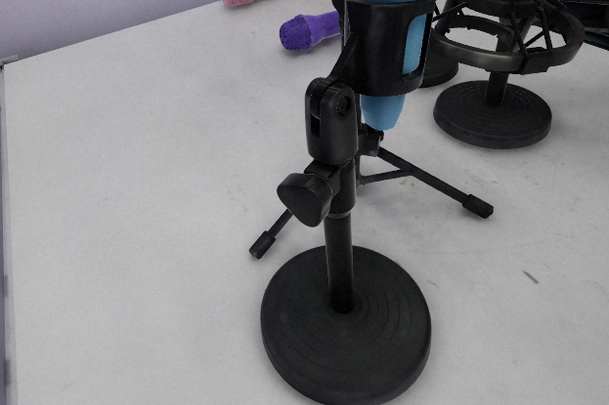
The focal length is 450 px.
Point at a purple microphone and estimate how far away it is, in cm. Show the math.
Location: (308, 27)
Edge pixels: (307, 14), (310, 47)
Span in pixels = sqrt((310 - 307)^2 + (47 - 14)^2) = 33 px
Real span: about 4.6 cm
Distance from the camera = focal length * real span / span in pixels = 450 * 4.6 / 33 = 62.7 cm
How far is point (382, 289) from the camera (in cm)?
31.0
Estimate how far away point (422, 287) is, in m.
0.330
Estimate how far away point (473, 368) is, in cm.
28.2
